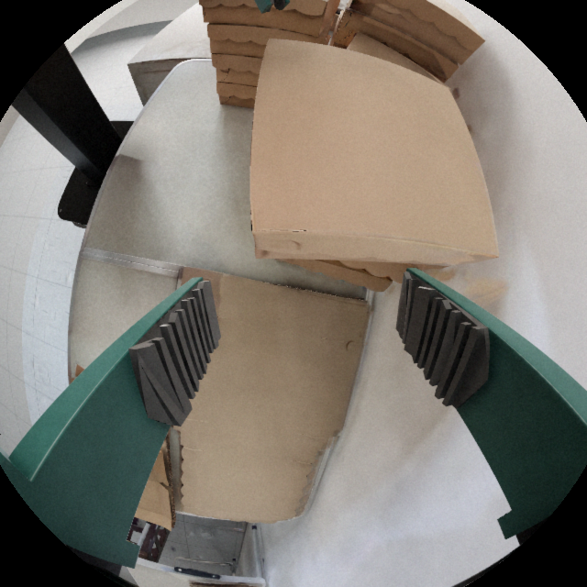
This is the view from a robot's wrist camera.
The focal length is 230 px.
How much left-right adjustment before the fingers are lined up with the spot at (x=421, y=152)? Use a full sentence.
Answer: The TCP must translate sideways to align with the spot at (x=421, y=152), by 0.090 m right.
How much reach is still needed along the approach axis to get level with the spot at (x=373, y=238)? Use a full sentence.
Answer: Along where the gripper points, the separation between its tips and the spot at (x=373, y=238) is 0.052 m.
How far is the spot at (x=274, y=304) laterally from where the fingertips are? Use a full sentence.
Answer: Compared with the fingertips, the spot at (x=274, y=304) sits off to the side by 0.035 m left.
vertical distance from gripper axis to the spot at (x=373, y=238) (end-effector frame)? Use a full sentence.
Answer: In the tool frame, the up-or-down offset from the tool line to the spot at (x=373, y=238) is 0.017 m up.
How should I move, left or right, to get my gripper in line with the spot at (x=373, y=238)? Use a full sentence.
Answer: Aligning the TCP with the spot at (x=373, y=238) requires a shift to the right.
